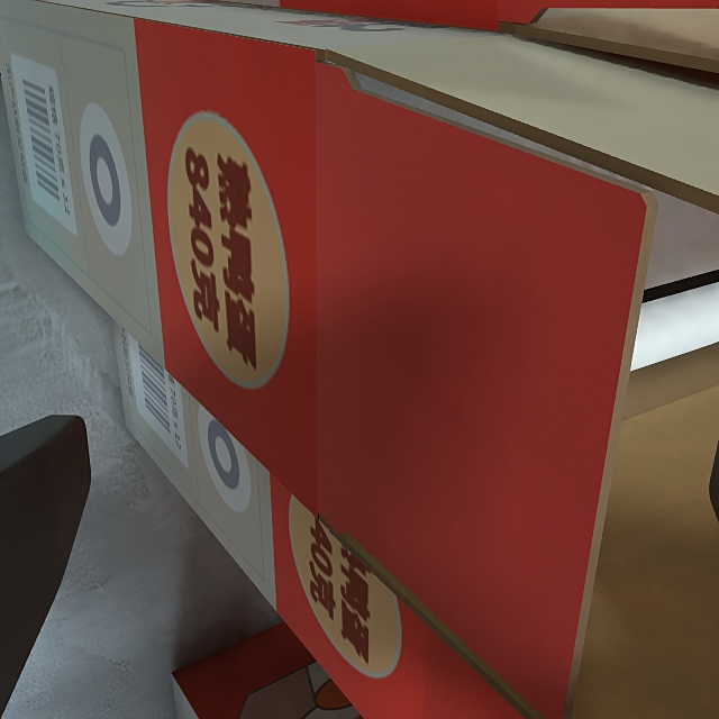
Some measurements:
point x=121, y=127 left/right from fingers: left 0.06 m
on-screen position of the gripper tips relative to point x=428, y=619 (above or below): above
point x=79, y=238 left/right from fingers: left 0.09 m
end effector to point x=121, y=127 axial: 0.11 m
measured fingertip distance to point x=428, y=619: 0.04 m
